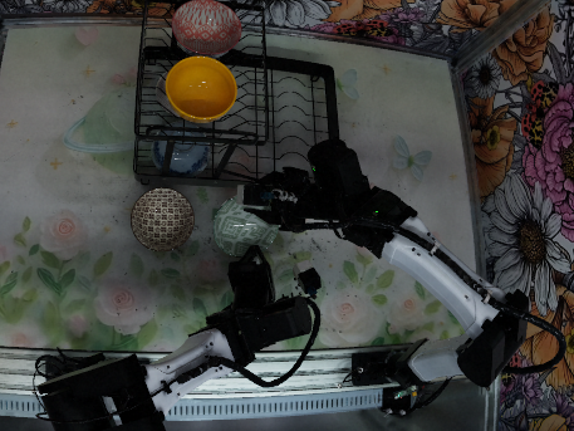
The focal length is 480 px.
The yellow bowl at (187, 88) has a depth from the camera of 750 millimeters.
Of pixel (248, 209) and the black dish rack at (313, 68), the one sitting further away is the black dish rack at (313, 68).
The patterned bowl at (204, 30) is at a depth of 786 millimeters.
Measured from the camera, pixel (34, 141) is 858 millimeters away.
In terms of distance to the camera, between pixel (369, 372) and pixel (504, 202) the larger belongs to pixel (504, 202).
